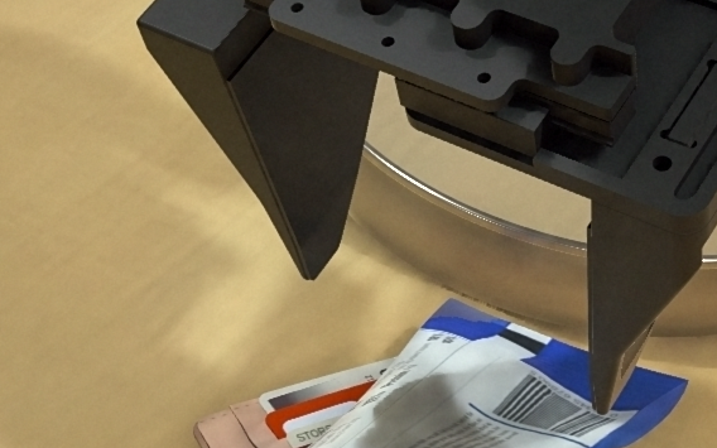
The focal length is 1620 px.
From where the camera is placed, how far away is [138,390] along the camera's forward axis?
1.417 ft

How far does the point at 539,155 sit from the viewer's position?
281 millimetres

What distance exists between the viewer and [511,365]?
0.411m

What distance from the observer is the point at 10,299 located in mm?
455

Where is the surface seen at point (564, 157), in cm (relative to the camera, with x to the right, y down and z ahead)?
(3.6, -1.2, 27.9)

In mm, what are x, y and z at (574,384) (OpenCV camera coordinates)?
(56, 41, 413)

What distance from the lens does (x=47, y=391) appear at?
0.428 metres

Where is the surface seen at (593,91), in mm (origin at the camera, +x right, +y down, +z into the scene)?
(40, -22, 272)

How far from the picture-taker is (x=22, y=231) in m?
0.478

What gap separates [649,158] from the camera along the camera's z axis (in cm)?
27.6

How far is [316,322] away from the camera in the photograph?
1.507ft

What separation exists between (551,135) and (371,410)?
0.130 m

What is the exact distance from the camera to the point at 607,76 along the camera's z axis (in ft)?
0.897
